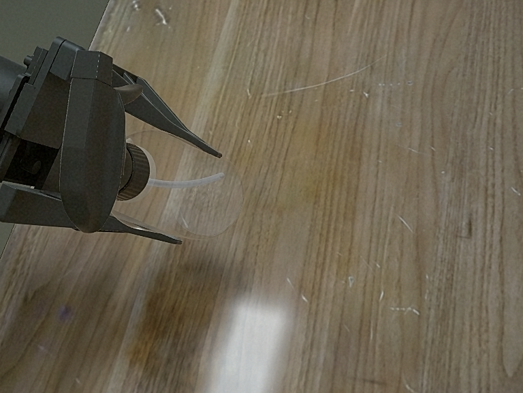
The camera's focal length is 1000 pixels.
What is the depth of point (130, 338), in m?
0.684
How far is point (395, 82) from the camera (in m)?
0.815
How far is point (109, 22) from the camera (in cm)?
86.6
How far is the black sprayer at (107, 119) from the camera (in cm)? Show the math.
Real size ≈ 8.9 cm
Edges: (101, 228), (111, 57)
Apparent size = √((111 - 101)² + (228 - 57)²) = 171 px
Depth = focal length × real size / apparent size = 1000 × 8.9 / 171 = 52.0 cm
